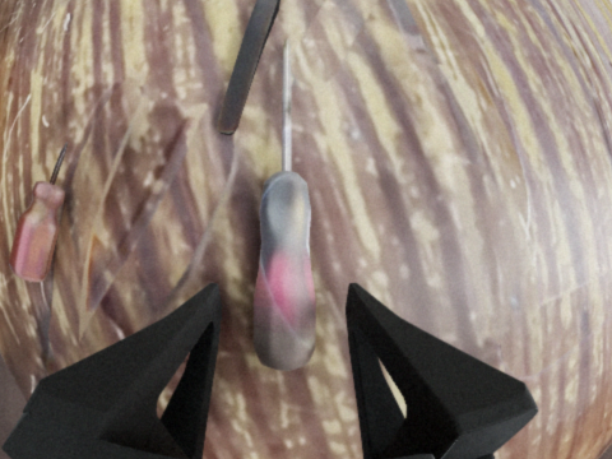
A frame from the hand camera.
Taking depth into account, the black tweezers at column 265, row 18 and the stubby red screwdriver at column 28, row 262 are 16 cm apart.
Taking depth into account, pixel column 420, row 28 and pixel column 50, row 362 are 27 cm apart.
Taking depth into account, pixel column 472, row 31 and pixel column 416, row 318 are 16 cm apart.
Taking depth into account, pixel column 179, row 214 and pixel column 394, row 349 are 10 cm apart.
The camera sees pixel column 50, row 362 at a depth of 12 cm.
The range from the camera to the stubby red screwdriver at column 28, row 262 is 10 cm.
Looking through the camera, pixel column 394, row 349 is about 7 cm away.
